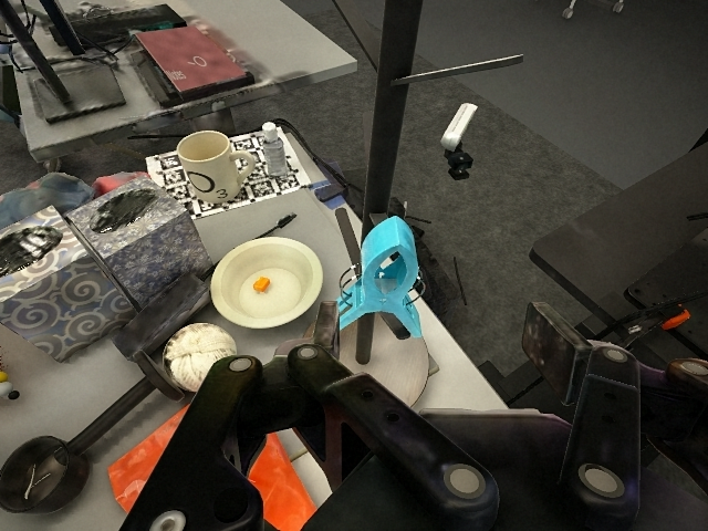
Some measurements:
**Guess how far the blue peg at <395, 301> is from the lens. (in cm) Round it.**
27

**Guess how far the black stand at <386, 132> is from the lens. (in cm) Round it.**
24

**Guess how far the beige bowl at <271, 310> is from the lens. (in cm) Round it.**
57

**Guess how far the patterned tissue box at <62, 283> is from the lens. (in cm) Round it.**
46

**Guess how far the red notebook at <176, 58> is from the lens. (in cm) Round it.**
96

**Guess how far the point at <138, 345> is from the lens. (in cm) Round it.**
49

